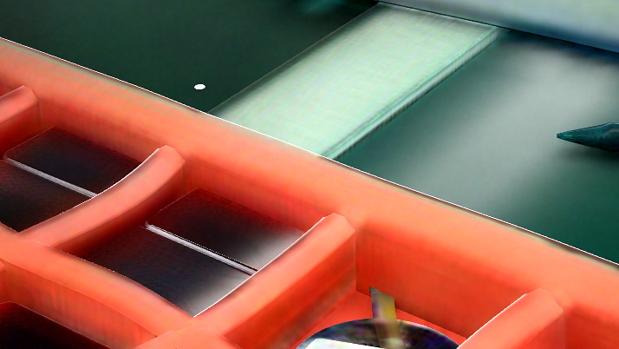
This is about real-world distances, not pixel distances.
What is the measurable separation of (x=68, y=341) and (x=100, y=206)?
4.6cm

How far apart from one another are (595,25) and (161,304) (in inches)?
9.60

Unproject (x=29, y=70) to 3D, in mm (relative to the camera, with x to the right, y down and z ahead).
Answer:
(-82, -31, 433)

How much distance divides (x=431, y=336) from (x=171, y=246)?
0.070 metres

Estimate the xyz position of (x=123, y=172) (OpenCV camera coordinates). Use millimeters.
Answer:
(-51, -1, 402)

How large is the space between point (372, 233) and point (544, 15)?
0.194 meters

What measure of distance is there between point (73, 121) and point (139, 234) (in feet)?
0.195

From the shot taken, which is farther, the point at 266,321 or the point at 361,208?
the point at 361,208

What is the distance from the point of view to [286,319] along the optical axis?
0.345 meters

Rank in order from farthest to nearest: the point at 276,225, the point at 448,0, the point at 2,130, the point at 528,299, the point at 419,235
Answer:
the point at 448,0
the point at 2,130
the point at 276,225
the point at 419,235
the point at 528,299

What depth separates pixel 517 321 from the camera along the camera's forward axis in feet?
1.058

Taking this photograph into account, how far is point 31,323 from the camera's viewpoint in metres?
0.341

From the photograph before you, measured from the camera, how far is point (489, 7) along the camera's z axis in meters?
0.536

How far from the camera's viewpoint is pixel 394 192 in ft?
1.206

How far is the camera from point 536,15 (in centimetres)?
52.8

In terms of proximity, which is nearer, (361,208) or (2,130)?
(361,208)

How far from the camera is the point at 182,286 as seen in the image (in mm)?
354

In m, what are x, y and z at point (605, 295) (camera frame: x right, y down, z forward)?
(0.066, 0.027, 0.329)

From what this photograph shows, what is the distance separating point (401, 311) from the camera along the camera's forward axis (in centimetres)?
36.3

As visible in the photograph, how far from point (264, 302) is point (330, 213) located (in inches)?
1.56

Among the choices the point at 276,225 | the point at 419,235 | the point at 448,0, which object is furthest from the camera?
the point at 448,0

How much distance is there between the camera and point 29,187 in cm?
39.5

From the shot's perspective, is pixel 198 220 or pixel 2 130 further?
pixel 2 130
